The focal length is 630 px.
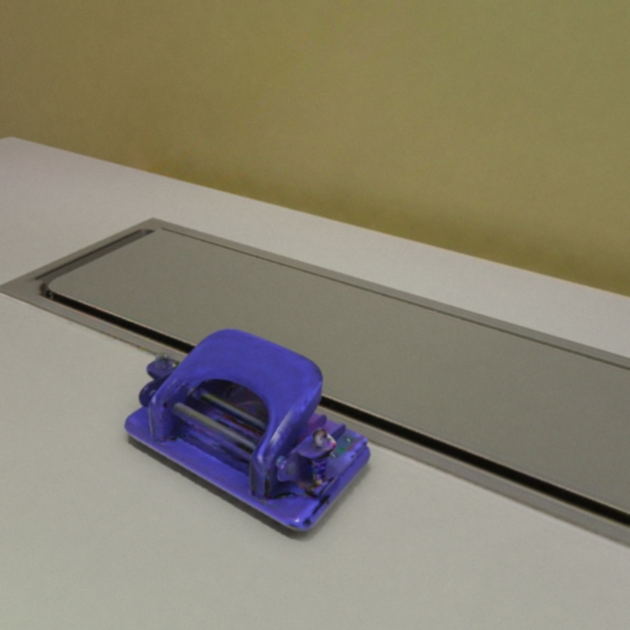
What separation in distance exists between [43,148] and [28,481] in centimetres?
46.2

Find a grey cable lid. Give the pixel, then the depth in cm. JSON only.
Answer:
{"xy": [182, 291], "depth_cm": 38.4}

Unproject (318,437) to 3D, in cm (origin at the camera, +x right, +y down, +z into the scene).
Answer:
(0.1, 4.4, 22.8)

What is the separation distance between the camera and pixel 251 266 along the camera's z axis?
0.420 m

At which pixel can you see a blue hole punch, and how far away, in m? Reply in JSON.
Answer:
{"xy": [243, 389], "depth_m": 0.286}

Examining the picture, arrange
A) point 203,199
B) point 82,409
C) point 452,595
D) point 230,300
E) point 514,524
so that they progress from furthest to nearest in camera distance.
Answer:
point 203,199
point 230,300
point 82,409
point 514,524
point 452,595

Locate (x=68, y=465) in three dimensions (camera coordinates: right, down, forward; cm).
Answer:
(-10.1, 6.1, 25.9)

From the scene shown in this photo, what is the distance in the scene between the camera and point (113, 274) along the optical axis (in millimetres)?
399

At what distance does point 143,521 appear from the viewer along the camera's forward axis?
0.236 metres

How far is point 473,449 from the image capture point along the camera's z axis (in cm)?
27.8

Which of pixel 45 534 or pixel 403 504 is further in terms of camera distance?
pixel 403 504

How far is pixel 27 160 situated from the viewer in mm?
584

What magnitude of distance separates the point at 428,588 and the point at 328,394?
109mm

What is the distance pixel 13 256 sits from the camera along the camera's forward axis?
416 millimetres

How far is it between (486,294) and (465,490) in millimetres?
179

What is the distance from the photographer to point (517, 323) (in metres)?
0.380

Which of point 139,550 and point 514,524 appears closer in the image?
point 139,550

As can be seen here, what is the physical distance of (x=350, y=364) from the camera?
0.328 m

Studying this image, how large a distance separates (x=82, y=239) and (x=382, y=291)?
0.214 meters
